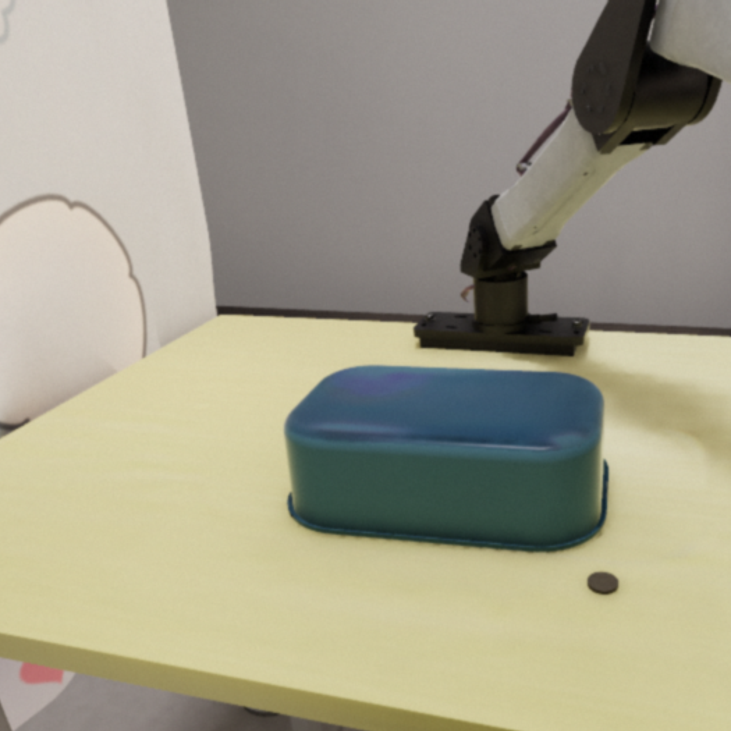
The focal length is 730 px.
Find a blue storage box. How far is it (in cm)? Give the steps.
Location: (528, 430)
Edges: (287, 452), (606, 464)
Span in pixels = √((606 - 287)² + (464 - 452)²) = 319 px
Real span ≈ 21.9 cm
Distance from the camera = focal length · real span / span in pixels = 730 · 21.9 / 319 = 50.1 cm
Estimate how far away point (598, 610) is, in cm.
43.2
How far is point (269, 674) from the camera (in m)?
0.398
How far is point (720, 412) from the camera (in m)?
0.665
